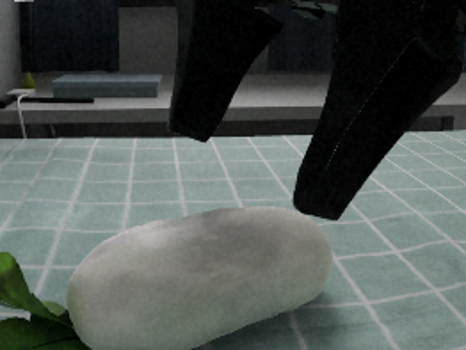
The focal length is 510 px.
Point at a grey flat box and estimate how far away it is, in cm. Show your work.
Location: (146, 89)
Opposite edges: (52, 86), (159, 86)
Span in the image = 159 - 52 = 107 px
Physical span ≈ 20.5 cm
Distance from the camera = focal length × physical span / span in the image = 510 × 20.5 / 107 = 97.7 cm
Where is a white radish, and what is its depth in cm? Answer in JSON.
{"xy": [144, 272], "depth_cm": 16.8}
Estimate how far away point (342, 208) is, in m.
0.164
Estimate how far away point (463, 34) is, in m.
0.139
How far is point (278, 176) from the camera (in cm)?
40.1
